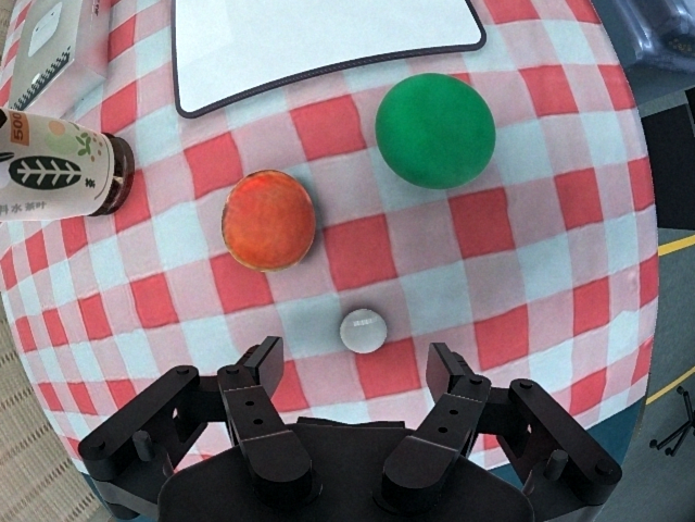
> Aligning with the point at (211, 195). Lateral correction? Vertical correction in cm? No need to be exact. Count right and down as positive.
[-10, -9]
> Looking at the image, is the point at (644, 236) situated on the gripper's left or right?
right
> How far would the fingers have to move in a straight line to touch the small white round disc in cm? No need to be exact.
4
> Sideways distance, fingertips to the point at (546, 214) in cm? No need to be exact. Count right as positive.
13
